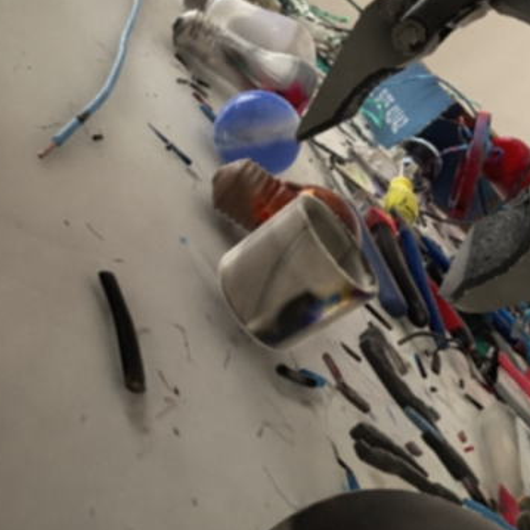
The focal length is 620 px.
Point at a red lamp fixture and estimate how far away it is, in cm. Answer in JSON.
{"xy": [507, 152], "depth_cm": 63.1}
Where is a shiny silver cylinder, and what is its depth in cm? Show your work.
Pixel: (263, 281)
Edge pixels: (260, 226), (327, 327)
Size in the image = √((327 - 260)² + (327 - 226)²) = 121 px
Physical size ≈ 3.9 cm
Depth = focal length × physical size / size in the image = 620 × 3.9 / 121 = 20.0 cm
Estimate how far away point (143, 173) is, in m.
0.245
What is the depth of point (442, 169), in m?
0.755
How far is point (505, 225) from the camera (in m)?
0.189
